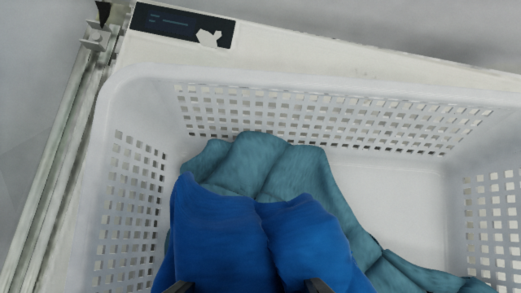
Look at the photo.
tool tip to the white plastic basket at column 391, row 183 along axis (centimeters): 20.3
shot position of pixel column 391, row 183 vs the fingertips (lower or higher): higher
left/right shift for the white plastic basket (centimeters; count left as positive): -13.5
